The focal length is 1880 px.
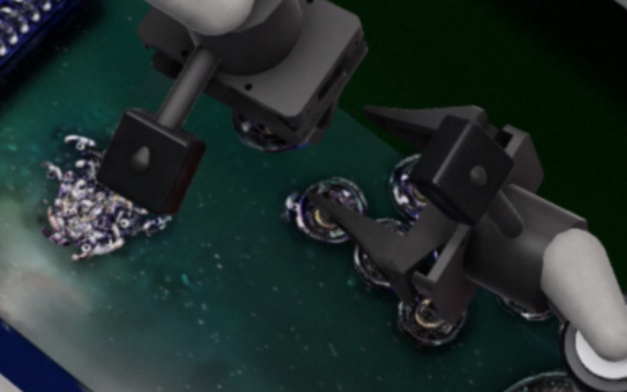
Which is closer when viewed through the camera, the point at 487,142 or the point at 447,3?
the point at 487,142

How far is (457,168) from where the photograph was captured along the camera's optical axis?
93.0 cm

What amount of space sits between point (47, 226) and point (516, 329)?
35.8cm

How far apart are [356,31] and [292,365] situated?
1.569ft

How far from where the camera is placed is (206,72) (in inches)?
36.64

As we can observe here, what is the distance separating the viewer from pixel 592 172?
143.2 cm

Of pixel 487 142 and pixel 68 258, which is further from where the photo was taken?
pixel 68 258

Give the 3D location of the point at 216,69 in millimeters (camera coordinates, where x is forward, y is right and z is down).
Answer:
(953, -49, -64)

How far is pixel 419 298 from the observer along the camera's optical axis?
138.7 cm

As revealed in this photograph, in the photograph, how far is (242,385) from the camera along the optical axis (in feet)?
4.51

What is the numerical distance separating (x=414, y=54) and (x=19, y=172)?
1.037 ft

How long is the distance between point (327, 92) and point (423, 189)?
0.07m

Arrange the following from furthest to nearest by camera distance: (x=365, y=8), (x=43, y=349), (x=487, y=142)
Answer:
(x=365, y=8), (x=43, y=349), (x=487, y=142)

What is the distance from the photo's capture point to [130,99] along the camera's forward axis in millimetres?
1440

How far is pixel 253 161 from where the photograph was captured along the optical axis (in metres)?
1.43

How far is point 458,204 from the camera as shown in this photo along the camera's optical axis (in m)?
0.94

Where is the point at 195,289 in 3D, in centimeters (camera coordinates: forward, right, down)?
(139.5, -8.8, 7.0)

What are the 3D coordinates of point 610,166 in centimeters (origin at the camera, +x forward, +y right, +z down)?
(143.4, 22.7, -2.2)

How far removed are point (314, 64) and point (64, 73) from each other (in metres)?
0.54

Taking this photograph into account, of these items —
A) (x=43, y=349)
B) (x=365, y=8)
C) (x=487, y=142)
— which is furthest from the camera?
(x=365, y=8)

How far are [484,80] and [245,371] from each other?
0.29 metres

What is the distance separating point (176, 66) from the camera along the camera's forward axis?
0.99 m
